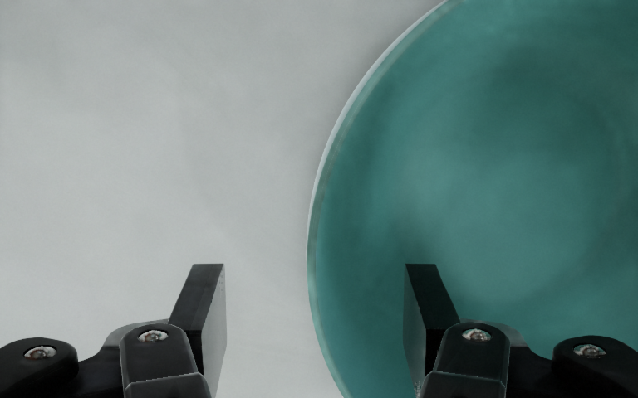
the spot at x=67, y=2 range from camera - 25 centimetres
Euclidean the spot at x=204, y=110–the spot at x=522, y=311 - 14 centimetres
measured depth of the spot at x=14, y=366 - 13 centimetres
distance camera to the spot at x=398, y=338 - 28 centimetres
